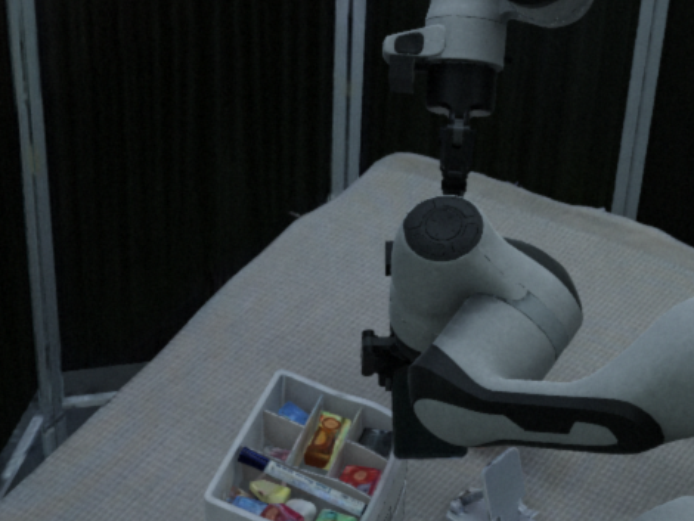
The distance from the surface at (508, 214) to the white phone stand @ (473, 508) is 2.1 feet.
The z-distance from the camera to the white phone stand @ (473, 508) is 7.0 feet.
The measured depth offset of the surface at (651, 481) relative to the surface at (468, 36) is 1.0 feet.
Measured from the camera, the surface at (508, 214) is 8.6 feet away.
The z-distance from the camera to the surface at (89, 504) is 7.0 feet.
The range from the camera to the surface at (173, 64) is 9.4 feet.
